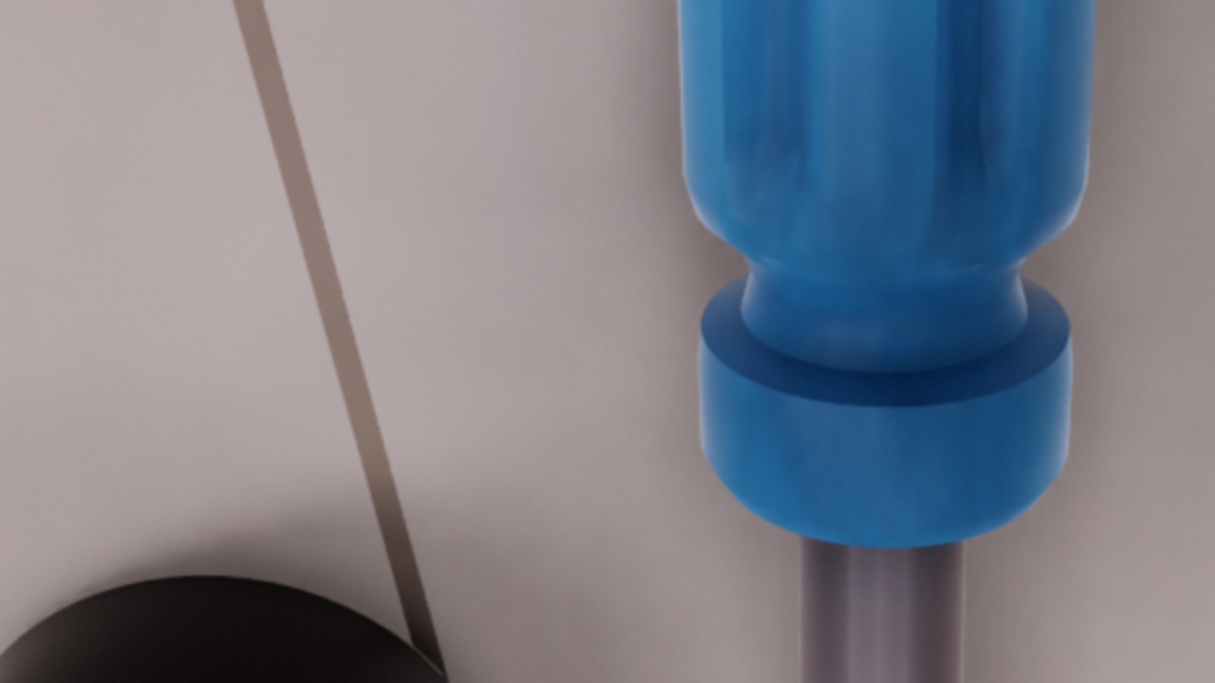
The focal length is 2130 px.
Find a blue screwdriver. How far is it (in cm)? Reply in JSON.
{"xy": [885, 73], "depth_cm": 12.0}
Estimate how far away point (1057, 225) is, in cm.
12.8
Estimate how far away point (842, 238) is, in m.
0.12
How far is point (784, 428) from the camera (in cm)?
13.3
